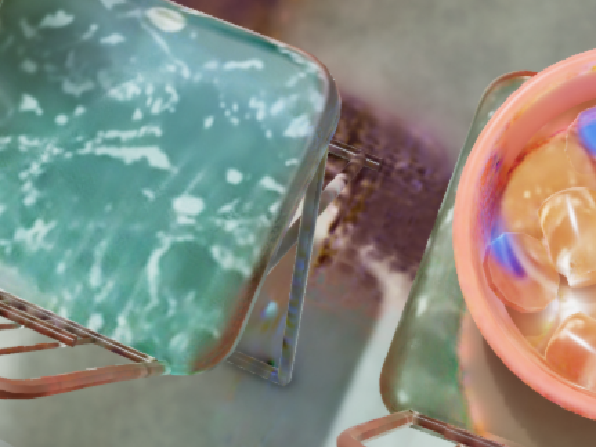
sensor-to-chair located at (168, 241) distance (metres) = 1.49
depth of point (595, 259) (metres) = 1.32
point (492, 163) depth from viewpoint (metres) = 1.35
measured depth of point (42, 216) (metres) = 1.52
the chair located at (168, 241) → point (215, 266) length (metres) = 0.06
